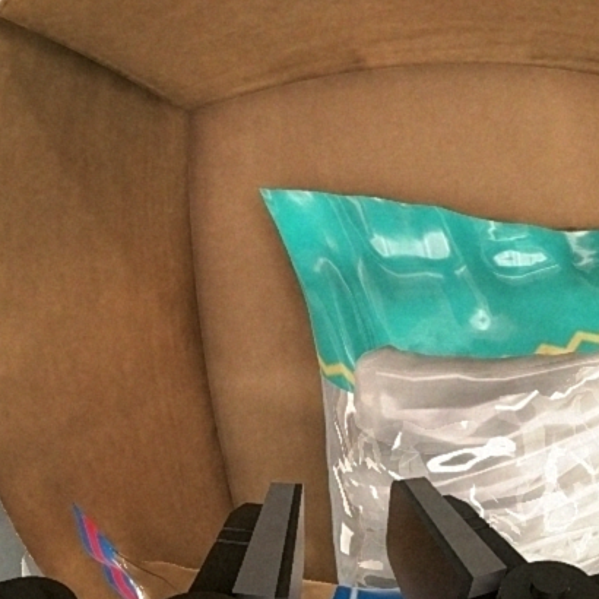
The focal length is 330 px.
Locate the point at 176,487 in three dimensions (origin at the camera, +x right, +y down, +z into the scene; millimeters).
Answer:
(-53, 79, 118)

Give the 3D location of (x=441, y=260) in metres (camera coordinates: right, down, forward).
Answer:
(0.044, -0.012, 0.095)

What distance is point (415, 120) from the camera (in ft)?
0.360

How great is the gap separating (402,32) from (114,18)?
9.6 cm

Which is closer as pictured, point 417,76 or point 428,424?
point 428,424

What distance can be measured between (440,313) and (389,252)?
0.081 ft

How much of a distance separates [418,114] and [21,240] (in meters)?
0.141

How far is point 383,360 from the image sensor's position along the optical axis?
0.080m

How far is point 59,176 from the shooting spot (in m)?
0.078

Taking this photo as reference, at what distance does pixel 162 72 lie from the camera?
4.00 inches

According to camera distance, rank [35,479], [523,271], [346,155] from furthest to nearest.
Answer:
[346,155], [523,271], [35,479]

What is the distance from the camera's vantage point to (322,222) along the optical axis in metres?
0.103

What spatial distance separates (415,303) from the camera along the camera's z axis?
92 millimetres

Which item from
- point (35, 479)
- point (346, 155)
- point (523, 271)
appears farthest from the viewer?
point (346, 155)

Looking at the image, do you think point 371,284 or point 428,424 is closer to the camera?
point 428,424

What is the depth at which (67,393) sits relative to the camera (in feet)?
0.263

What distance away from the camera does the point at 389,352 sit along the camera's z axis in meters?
0.082

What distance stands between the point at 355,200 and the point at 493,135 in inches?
2.55

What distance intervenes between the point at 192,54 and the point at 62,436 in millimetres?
135

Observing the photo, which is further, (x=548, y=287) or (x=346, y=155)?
(x=346, y=155)

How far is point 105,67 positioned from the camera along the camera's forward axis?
0.291 ft

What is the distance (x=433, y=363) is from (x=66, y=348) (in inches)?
4.08

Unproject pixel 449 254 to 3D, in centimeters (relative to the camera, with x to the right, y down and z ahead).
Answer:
(4.6, -1.4, 9.4)
